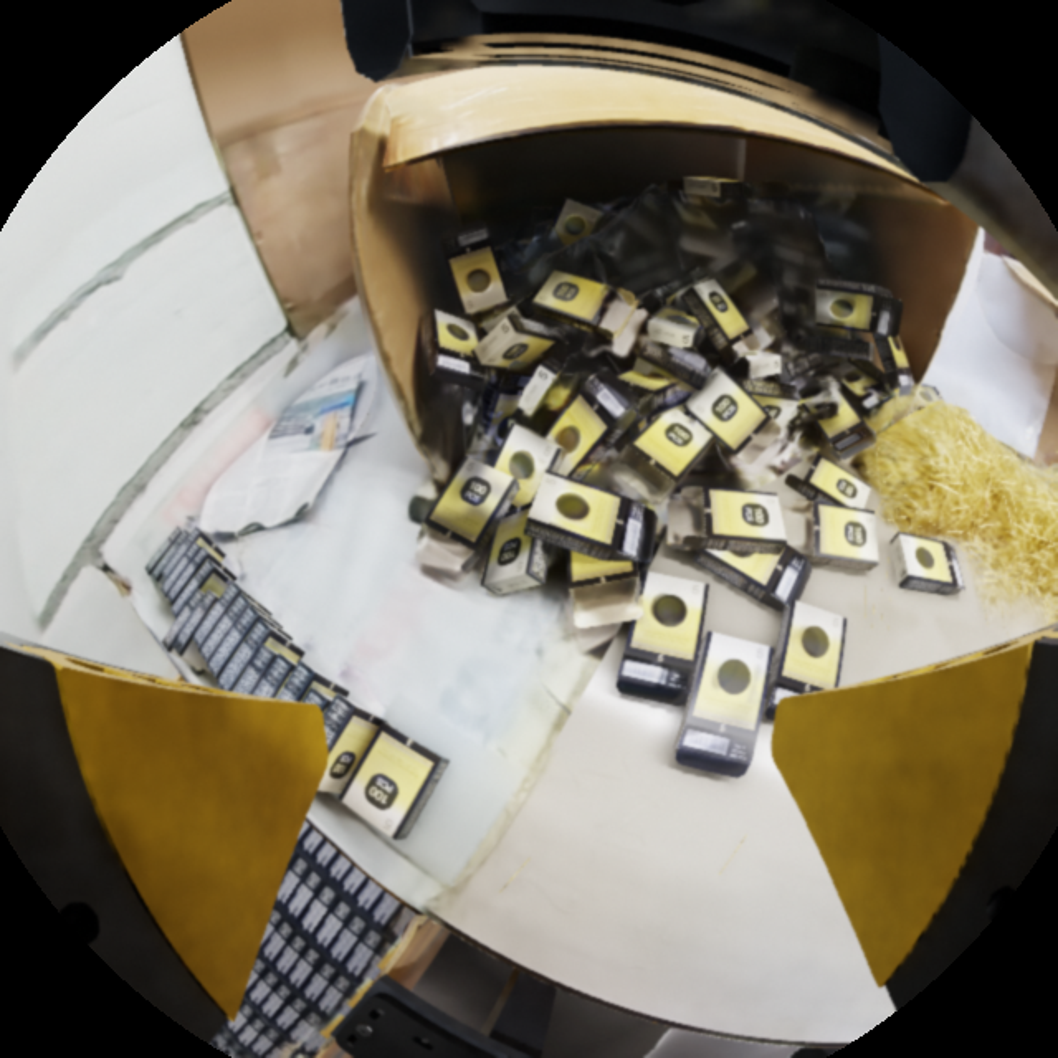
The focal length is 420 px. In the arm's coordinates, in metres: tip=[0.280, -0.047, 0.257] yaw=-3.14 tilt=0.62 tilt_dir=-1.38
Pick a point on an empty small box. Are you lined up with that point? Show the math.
Empty small box: at (614, 584)
Spot straight below the gripper: (578, 779)
Error right in the picture ≈ 0.033 m
Error up in the picture ≈ 0.136 m
Picture right, in the arm's axes = (cos(yaw), sin(yaw)) = (cos(-3.14), sin(-3.14)) = (-1.000, -0.002)
Picture up, in the arm's axes = (-sin(yaw), cos(yaw)) = (0.002, -1.000)
Move = error right * picture right + error up * picture up = 0.033 * (-1.000, -0.002) + 0.136 * (0.002, -1.000) = (-0.033, -0.136) m
Target = tip + move = (0.280, -0.047) + (-0.033, -0.136) = (0.247, -0.183) m
Distance to move = sqrt((-0.033)^2 + (-0.136)^2) = 0.140 m
Lined up (within 0.02 m)? 0.140 >= 0.02, so no
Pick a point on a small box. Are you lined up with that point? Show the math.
Small box: at (671, 318)
Spot straight below the gripper: (578, 779)
Error right in the picture ≈ 0.120 m
Error up in the picture ≈ 0.356 m
Picture right, in the arm's axes = (cos(yaw), sin(yaw)) = (cos(-3.14), sin(-3.14)) = (-1.000, -0.002)
Picture up, in the arm's axes = (-sin(yaw), cos(yaw)) = (0.002, -1.000)
Move = error right * picture right + error up * picture up = 0.120 * (-1.000, -0.002) + 0.356 * (0.002, -1.000) = (-0.119, -0.356) m
Target = tip + move = (0.280, -0.047) + (-0.119, -0.356) = (0.161, -0.403) m
Distance to move = sqrt((-0.119)^2 + (-0.356)^2) = 0.375 m
Lined up (within 0.02 m)? 0.375 >= 0.02, so no
